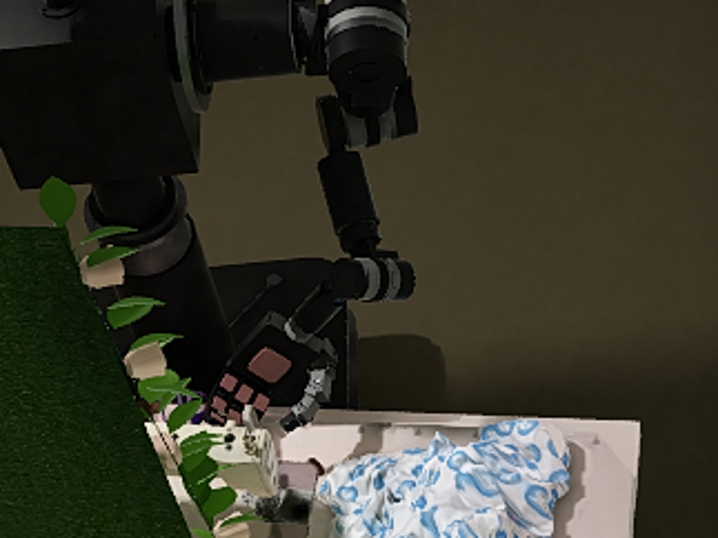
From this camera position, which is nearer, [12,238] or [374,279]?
[12,238]

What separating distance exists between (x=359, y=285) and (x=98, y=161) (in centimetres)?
46.2

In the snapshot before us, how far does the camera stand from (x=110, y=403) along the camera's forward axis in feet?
9.416

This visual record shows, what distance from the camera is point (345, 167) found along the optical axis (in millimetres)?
3927

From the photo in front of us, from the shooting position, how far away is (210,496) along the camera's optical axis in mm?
3157

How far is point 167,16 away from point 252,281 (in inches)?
45.59

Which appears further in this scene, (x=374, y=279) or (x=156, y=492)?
(x=374, y=279)

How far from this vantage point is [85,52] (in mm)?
3576

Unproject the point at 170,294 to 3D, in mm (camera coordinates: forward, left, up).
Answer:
(4101, 326, -44)

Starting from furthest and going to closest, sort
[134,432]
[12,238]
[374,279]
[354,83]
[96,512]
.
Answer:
[374,279]
[354,83]
[96,512]
[134,432]
[12,238]

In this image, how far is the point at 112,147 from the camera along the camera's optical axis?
12.344 feet

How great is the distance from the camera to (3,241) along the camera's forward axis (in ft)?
8.552

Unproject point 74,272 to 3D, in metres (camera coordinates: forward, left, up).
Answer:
(2.638, 0.315, -0.004)

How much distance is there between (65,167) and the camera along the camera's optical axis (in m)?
3.802

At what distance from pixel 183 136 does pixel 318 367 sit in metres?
0.500

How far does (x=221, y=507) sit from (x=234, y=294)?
1.563 meters

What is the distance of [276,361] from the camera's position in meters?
3.992

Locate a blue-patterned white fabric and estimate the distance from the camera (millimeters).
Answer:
(463, 523), 3847 millimeters
